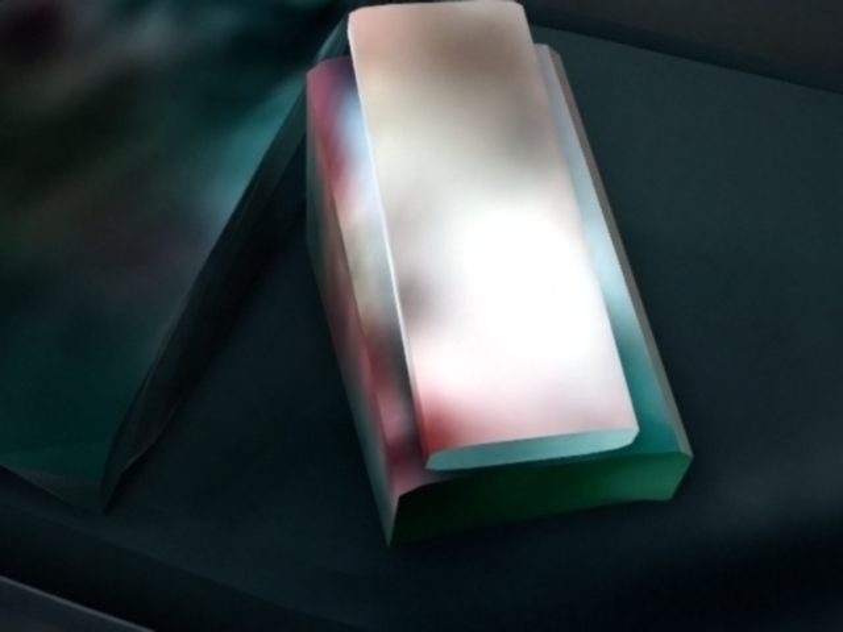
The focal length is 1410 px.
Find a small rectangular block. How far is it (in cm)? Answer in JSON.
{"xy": [460, 194], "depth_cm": 28.4}
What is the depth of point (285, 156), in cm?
34.2
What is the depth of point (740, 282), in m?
0.352
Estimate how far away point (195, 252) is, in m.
0.313
